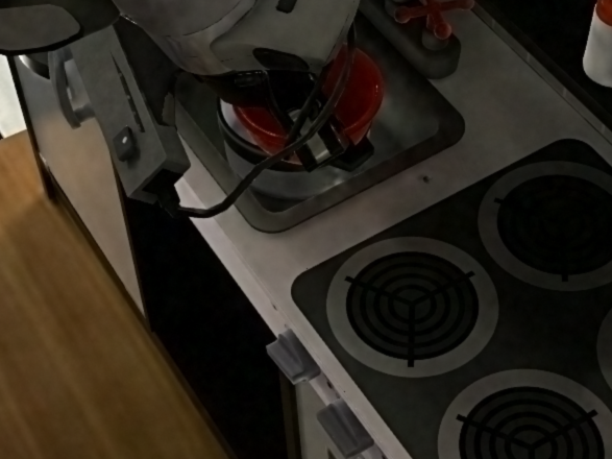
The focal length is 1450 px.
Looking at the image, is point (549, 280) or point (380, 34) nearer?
point (549, 280)

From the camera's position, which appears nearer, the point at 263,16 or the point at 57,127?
the point at 263,16

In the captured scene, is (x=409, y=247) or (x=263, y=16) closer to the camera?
(x=263, y=16)

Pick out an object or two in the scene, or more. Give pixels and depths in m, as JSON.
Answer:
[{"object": "red cross-shaped knob", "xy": [433, 23], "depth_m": 1.110}]

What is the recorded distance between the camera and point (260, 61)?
80.9cm

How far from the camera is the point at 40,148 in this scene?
167.0 centimetres

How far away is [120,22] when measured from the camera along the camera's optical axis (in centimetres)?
87.6

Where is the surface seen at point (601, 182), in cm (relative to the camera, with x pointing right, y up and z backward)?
(21.4, 3.5, -106.5)

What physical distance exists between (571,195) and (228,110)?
290mm

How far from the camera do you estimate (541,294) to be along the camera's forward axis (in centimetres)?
100.6

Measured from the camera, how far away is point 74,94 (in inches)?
53.29

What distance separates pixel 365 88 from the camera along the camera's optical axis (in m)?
1.047

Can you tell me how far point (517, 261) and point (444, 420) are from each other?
139 mm

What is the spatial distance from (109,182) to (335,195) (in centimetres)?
38.5

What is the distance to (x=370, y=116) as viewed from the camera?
1.001 meters

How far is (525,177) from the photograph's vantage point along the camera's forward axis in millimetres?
1070

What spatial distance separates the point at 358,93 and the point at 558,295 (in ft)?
0.667

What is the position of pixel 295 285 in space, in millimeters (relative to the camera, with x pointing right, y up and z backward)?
(-7, -39, -1019)
